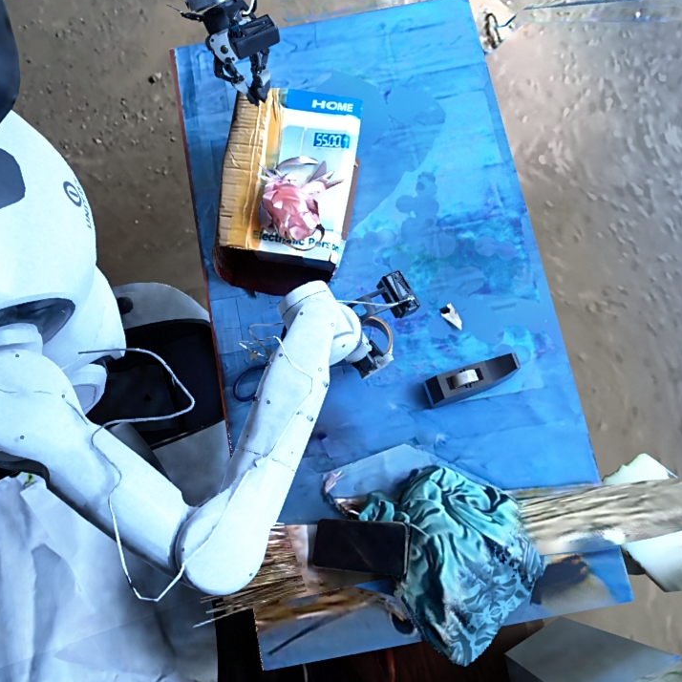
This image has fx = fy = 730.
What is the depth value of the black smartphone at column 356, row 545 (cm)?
roughly 116 cm
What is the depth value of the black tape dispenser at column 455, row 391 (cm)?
roughly 122 cm
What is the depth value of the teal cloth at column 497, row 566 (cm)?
roughly 114 cm
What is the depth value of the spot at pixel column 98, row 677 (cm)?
roughly 136 cm
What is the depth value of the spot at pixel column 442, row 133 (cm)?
roughly 141 cm
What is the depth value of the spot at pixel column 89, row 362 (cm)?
roughly 124 cm
